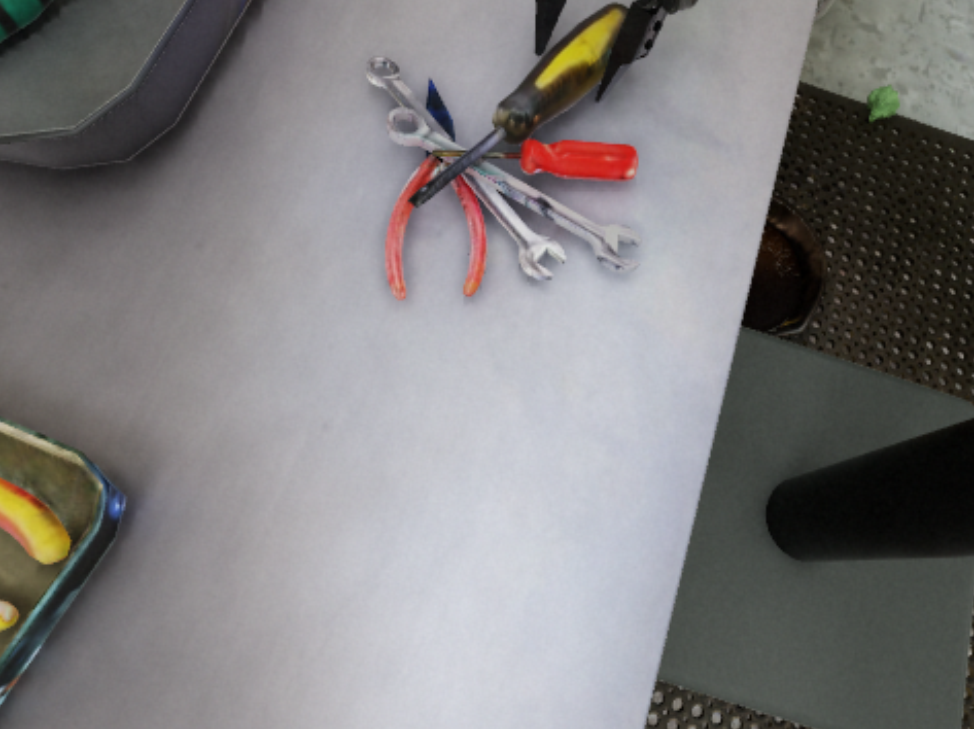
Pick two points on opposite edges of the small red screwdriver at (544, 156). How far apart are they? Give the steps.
Real size: about 8.6 cm
Edge pixels: (486, 153), (638, 163)
Size in pixels = sqrt((638 - 486)^2 + (163 - 153)^2) = 152 px
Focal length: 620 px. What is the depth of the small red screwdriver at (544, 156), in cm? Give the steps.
Distance from the camera = focal length * real size / size in pixels = 620 * 8.6 / 152 = 35.1 cm
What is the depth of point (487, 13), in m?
0.399
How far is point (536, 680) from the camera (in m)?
0.295
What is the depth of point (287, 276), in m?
0.336
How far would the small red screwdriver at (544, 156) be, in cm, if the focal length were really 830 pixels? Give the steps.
Distance from the camera = focal length * real size / size in pixels = 830 * 8.6 / 152 = 47.0 cm
